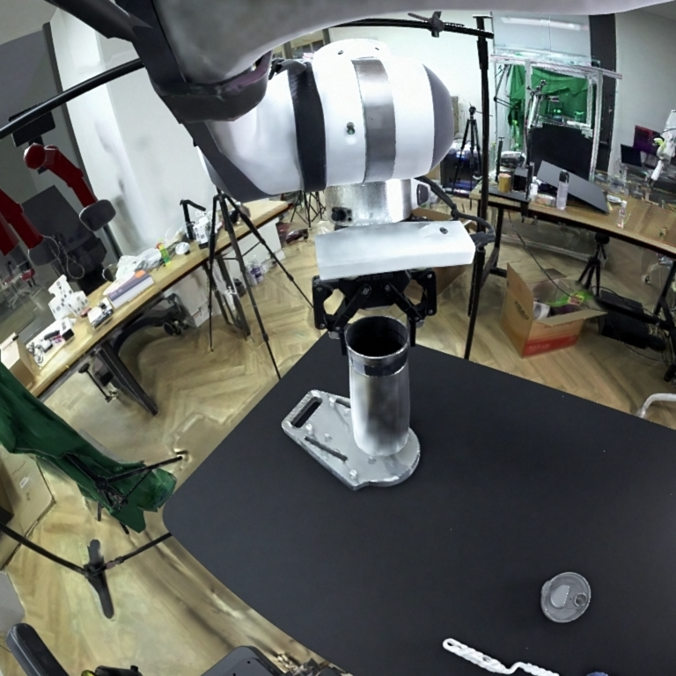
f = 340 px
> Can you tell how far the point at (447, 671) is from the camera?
308 mm
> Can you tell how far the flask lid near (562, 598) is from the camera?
337 mm
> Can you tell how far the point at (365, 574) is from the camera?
456 mm
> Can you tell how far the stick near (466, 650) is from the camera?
316 mm
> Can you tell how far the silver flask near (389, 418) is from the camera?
472 mm
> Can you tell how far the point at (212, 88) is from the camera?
82 mm
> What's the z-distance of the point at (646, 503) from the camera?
411 mm
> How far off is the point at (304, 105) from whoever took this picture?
163 mm
